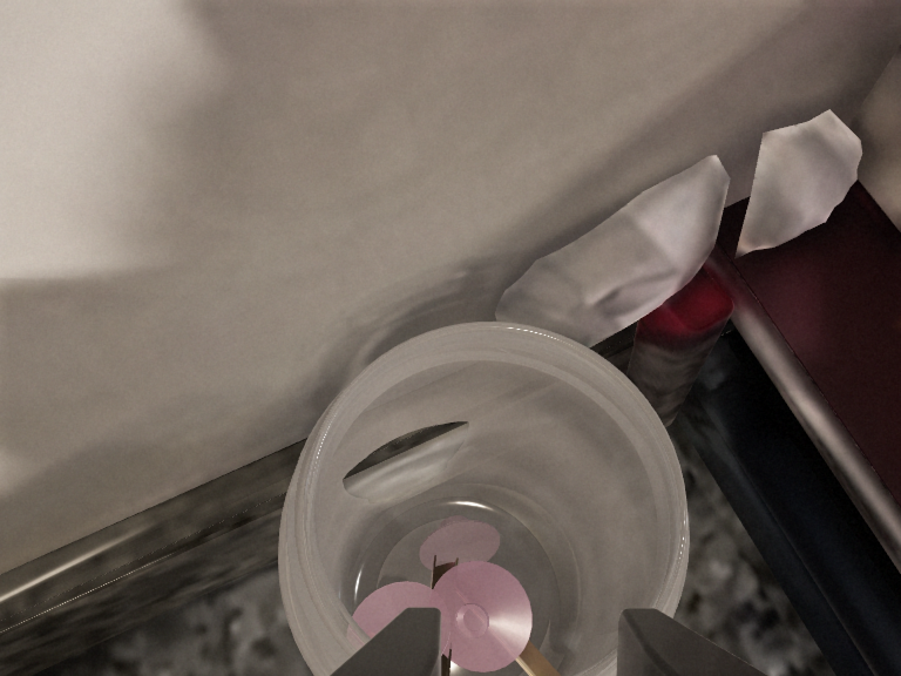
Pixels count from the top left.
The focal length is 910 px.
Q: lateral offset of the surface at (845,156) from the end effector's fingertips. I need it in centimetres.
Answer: Should be 7.4 centimeters right.
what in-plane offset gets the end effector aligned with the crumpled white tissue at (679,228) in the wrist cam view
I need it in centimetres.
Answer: Just 4.1 centimeters right and 4.2 centimeters up.
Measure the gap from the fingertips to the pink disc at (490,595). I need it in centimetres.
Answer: Distance is 14.7 centimeters.
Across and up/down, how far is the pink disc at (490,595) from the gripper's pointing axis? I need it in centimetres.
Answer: Move 0.1 centimeters right and 6.0 centimeters down.
